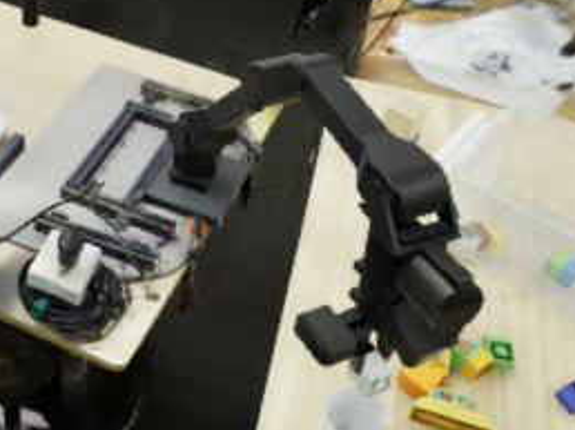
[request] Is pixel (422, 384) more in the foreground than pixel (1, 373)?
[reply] Yes
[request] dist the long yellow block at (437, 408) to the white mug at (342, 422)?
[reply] 0.12 m
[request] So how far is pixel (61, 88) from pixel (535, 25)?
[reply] 1.14 m
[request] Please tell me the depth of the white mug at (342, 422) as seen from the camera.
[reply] 1.14 m
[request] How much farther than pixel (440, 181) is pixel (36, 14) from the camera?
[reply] 0.79 m
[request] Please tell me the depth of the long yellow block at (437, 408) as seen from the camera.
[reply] 1.16 m
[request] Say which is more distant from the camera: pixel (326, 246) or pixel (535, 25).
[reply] Pixel (535, 25)
